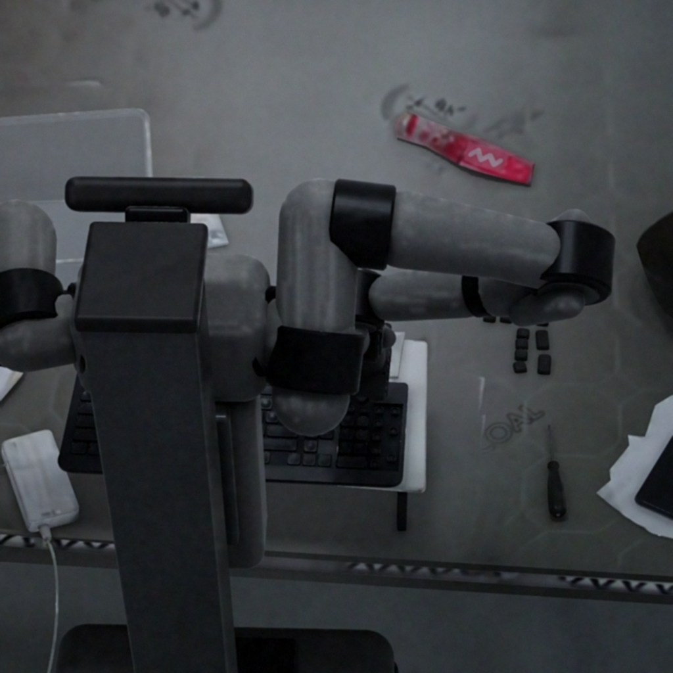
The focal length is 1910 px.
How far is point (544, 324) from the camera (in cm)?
270.4
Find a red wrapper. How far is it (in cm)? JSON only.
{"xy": [504, 163], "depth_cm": 291.4}
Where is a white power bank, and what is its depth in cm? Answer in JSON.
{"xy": [38, 451], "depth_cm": 253.0}
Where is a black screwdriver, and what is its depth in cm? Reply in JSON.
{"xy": [554, 491], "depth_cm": 247.9}
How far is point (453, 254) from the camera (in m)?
1.915
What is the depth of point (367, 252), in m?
1.910
